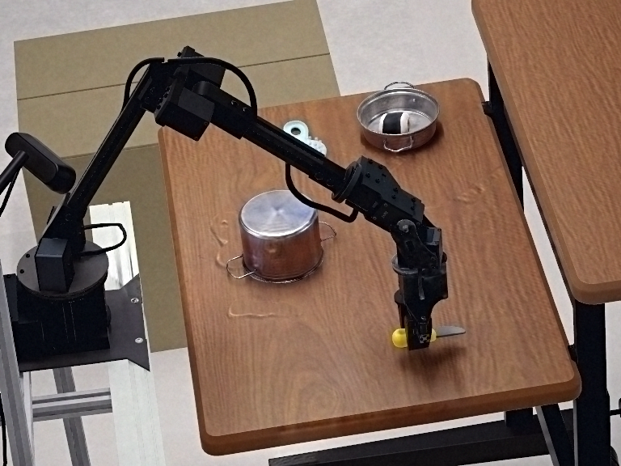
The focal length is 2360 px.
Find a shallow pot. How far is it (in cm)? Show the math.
Pixel: (393, 98)
Edge pixels: (366, 138), (434, 97)
Size in pixels = √((434 − 366)² + (138 − 97)²) = 79 px
Real size ≈ 10.2 cm
Distance from the camera = focal length × real size ÷ size in pixels = 2360 × 10.2 ÷ 79 = 304.7 cm
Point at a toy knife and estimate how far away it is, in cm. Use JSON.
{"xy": [445, 331], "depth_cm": 256.6}
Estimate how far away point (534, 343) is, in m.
2.57
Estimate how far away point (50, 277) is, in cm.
251.6
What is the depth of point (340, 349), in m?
2.60
